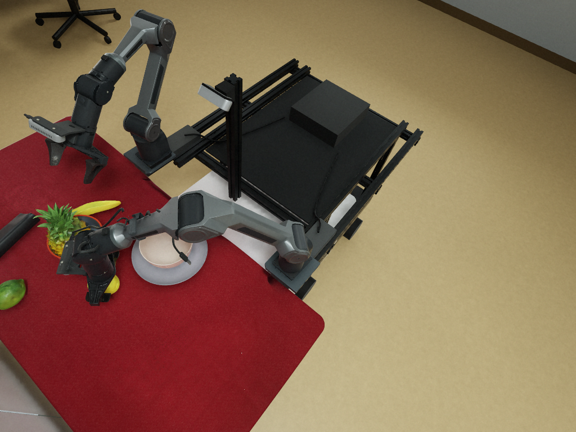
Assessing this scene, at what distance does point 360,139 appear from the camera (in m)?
1.42

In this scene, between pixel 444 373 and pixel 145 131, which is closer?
pixel 145 131

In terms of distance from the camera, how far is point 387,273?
76.62 inches

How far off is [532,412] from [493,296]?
1.899 ft

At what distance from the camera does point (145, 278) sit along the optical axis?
3.181 feet

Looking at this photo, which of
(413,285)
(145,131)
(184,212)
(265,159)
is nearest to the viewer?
(184,212)

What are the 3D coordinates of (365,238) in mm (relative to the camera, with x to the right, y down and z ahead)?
(471, 138, 2054)

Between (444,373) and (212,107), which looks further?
(212,107)

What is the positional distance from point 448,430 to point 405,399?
219 mm

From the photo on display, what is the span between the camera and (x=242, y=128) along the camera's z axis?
4.496 feet

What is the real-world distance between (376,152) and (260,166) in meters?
0.47

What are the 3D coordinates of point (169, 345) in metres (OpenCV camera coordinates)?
(-0.317, 0.344, 0.904)

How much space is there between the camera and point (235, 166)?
1.01m

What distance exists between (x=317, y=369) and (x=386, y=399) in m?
0.34

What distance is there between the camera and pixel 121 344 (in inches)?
35.08

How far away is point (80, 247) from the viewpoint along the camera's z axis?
0.69m

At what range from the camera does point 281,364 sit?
2.995ft
